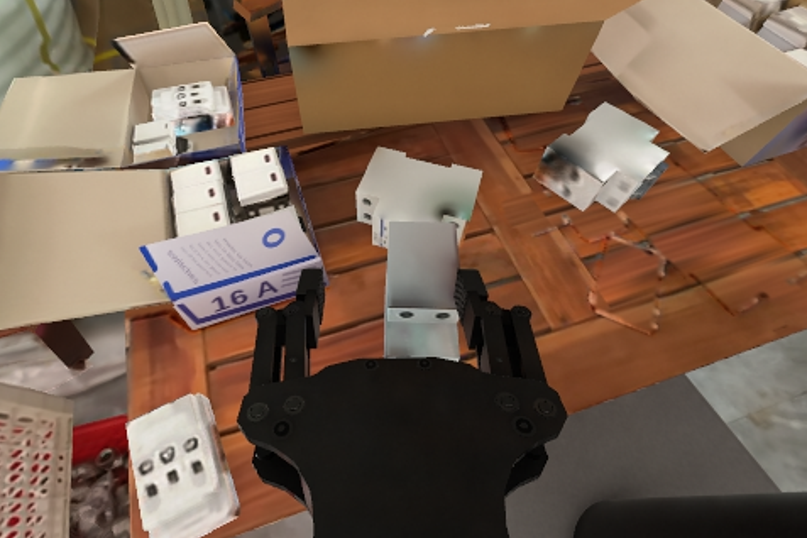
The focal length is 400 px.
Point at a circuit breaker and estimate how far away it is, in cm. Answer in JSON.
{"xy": [594, 168], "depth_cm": 33.1}
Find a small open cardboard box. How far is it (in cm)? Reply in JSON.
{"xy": [83, 242], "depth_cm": 26.5}
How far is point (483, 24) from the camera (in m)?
0.33
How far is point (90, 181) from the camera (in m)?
0.30
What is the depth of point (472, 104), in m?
0.41
